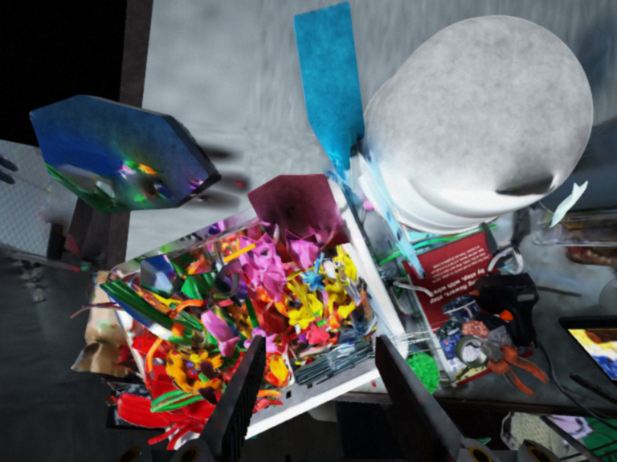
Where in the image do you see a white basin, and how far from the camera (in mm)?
(516, 108), 255 mm

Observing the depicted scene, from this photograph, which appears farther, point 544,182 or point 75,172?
point 75,172

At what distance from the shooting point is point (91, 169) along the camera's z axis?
34.1cm

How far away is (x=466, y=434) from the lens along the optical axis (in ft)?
2.353

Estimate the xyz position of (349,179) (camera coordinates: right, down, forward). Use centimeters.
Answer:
(7.2, -9.2, 35.1)

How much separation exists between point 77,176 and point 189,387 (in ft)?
1.295

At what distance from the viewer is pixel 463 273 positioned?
0.362 metres

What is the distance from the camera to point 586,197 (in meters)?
0.312

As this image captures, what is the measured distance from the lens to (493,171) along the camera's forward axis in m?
0.252

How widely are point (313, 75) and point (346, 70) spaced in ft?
0.197

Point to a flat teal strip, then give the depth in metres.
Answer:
[328,107], 0.353 metres

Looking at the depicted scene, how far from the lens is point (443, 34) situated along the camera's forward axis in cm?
26.1

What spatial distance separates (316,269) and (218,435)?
0.235 metres

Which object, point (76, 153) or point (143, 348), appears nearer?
point (143, 348)

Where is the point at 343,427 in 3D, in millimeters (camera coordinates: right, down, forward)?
(116, 654, 657)

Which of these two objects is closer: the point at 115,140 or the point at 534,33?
the point at 534,33

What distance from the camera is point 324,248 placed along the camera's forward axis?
0.306m

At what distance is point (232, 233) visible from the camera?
1.054 feet

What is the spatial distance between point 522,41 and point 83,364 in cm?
83.0
